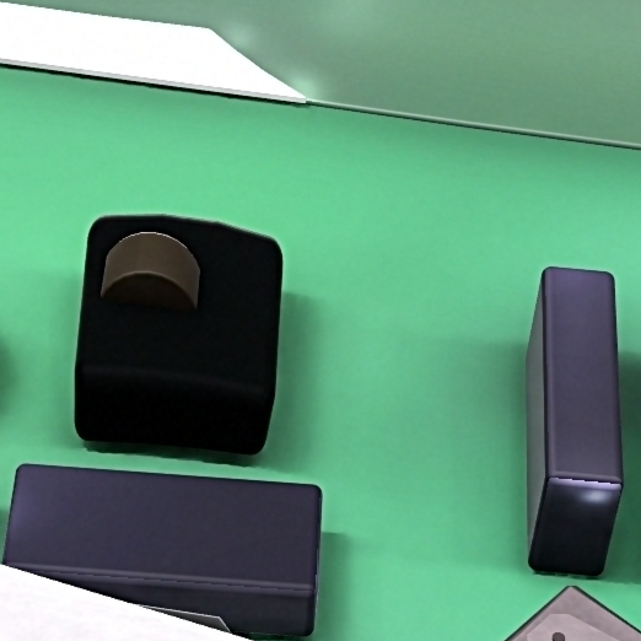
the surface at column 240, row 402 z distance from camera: 1.2 m
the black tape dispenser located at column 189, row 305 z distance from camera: 1.2 m
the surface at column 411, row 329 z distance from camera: 1.3 m
